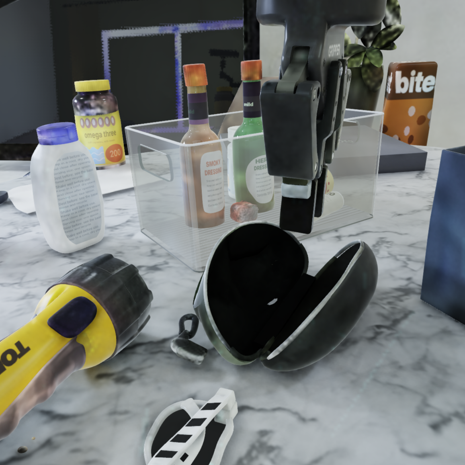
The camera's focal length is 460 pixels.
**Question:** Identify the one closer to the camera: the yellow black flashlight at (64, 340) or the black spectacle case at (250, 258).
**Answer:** The yellow black flashlight, I think.

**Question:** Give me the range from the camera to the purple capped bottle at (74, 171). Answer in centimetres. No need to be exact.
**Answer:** Its depth is about 48 centimeters.

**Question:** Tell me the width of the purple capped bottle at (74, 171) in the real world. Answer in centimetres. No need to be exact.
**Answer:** 7 centimeters, roughly.

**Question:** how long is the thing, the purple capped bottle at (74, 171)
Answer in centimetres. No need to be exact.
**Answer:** around 12 centimeters

